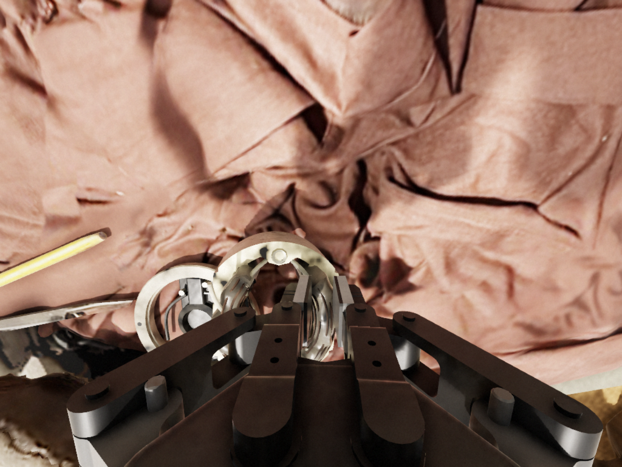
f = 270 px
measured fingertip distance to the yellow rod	277 mm
